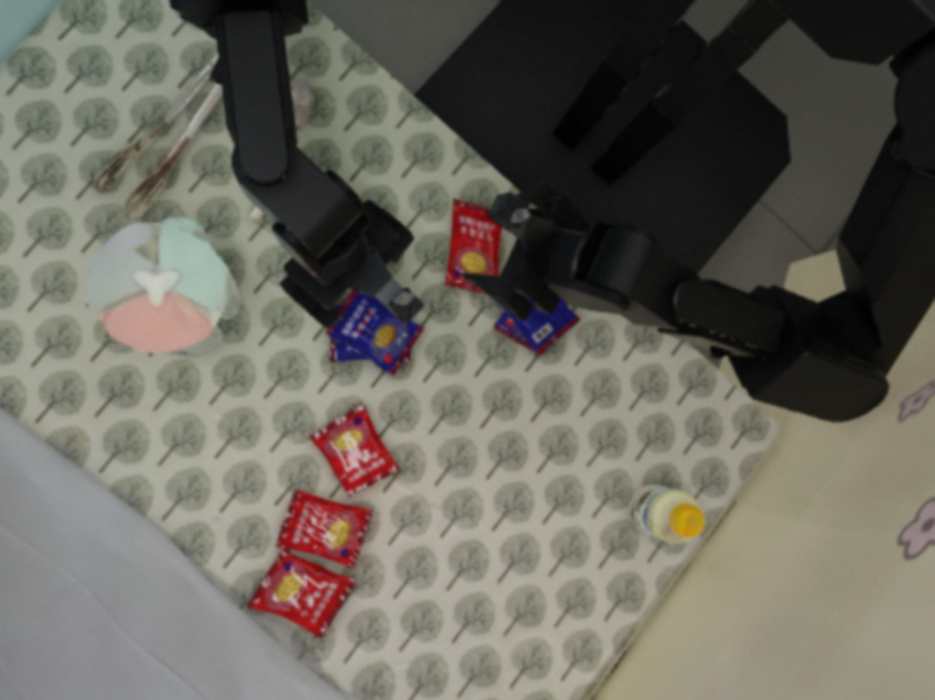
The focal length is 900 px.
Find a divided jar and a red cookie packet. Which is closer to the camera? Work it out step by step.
Divided jar: pixel (128, 297), depth ≈ 89.5 cm
Red cookie packet: pixel (307, 527), depth ≈ 104.2 cm
Depths: 89.5 < 104.2
Closer: divided jar
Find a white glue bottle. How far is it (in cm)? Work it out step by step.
Position in the image: (655, 520)
Edges: (654, 536), (670, 489)
Apparent span = √((670 − 654)² + (536 − 489)²) = 50 px
True span ≈ 5.7 cm
Distance from the camera = focal length × true span / apparent span = 900 × 5.7 / 50 = 102.6 cm
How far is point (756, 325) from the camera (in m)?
0.88
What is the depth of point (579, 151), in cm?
165.0
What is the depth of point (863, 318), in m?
0.95
